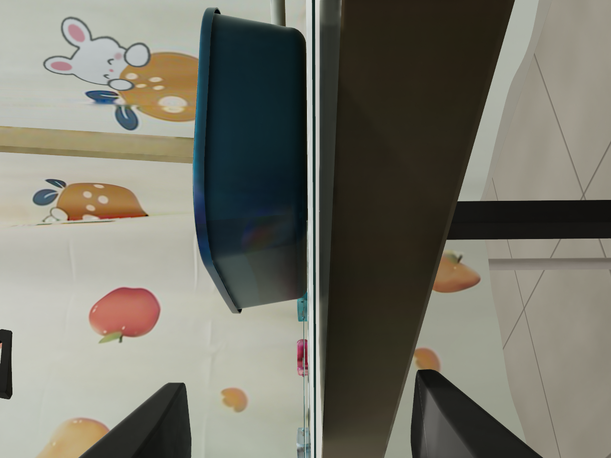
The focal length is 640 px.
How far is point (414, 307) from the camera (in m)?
0.115
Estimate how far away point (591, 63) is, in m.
1.668
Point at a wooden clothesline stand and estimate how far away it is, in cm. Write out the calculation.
Location: (124, 145)
Edges: (95, 157), (97, 131)
Apparent span = sqrt((97 - 95)^2 + (157 - 131)^2) = 26 px
True span ≈ 2.9 cm
Distance = focal length * true span / apparent span = 640 * 2.9 / 26 = 71.4 cm
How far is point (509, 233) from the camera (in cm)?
90.1
